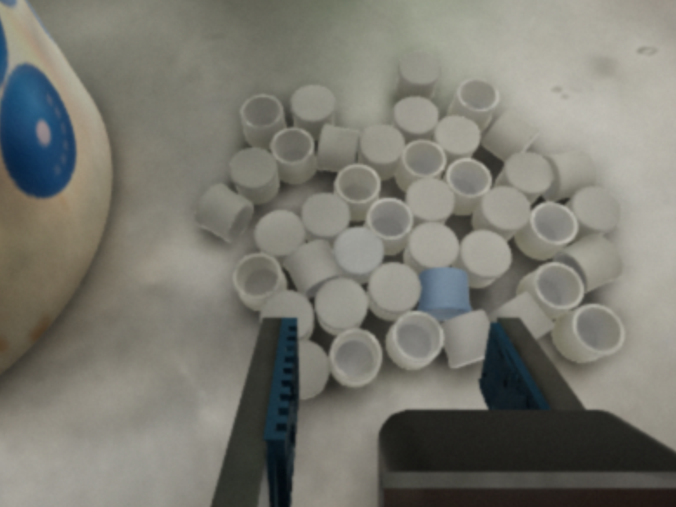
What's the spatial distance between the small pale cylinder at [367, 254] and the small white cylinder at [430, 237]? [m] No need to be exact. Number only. 0.03
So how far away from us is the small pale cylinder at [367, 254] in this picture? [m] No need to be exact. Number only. 0.19
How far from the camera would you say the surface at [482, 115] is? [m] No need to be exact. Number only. 0.22
